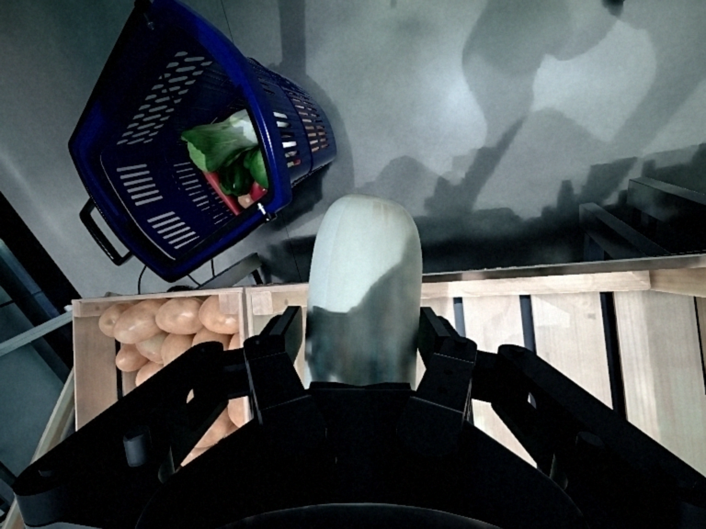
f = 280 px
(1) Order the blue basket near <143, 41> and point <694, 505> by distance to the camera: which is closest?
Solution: point <694, 505>
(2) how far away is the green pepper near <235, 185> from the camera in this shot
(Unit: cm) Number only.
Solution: 73.0
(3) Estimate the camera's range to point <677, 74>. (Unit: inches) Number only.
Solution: 18.6
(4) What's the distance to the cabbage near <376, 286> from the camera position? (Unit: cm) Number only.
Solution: 11.0
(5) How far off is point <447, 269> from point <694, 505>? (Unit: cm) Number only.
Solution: 74.1
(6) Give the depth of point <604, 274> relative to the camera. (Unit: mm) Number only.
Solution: 281
